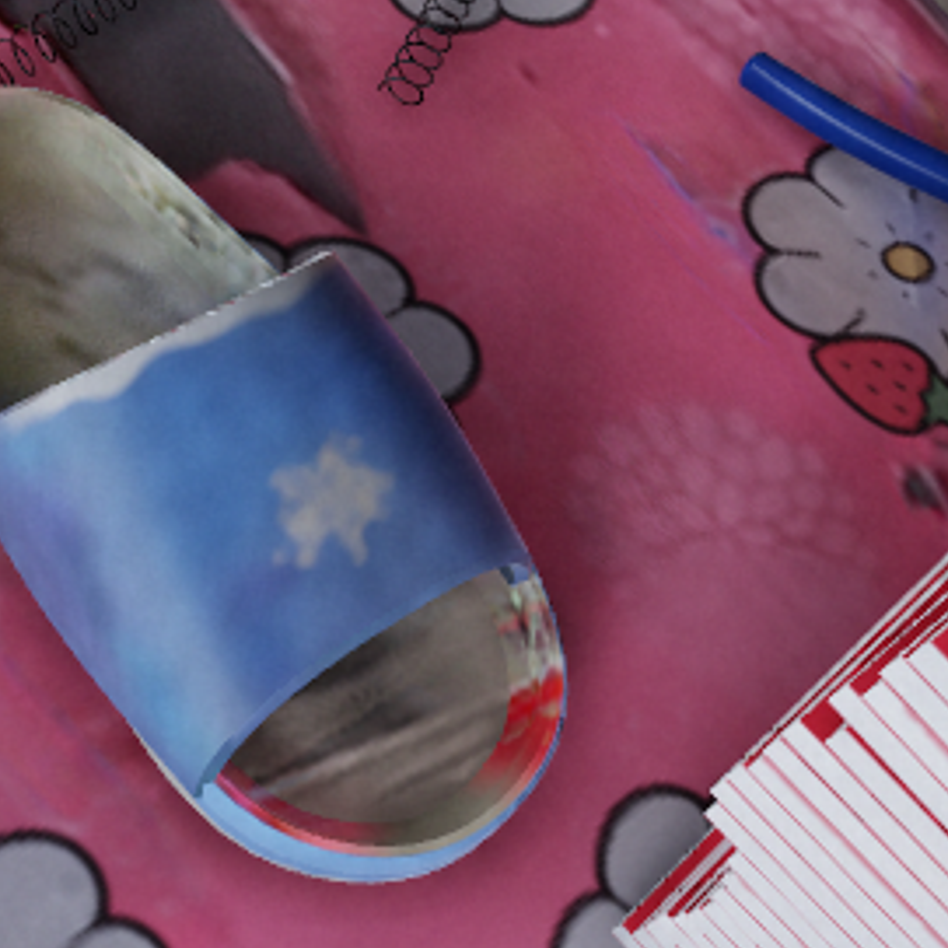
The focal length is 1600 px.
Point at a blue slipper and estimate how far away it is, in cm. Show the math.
Position in the image: (313, 582)
Endpoints: (31, 590), (403, 343)
Span in the image = √((403 − 31)² + (590 − 343)²) = 447 px
Real span ≈ 7.7 cm
Depth = focal length × real span / span in the image = 1600 × 7.7 / 447 = 27.6 cm
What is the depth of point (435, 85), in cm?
37.3
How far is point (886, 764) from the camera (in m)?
0.202
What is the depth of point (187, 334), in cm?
25.8
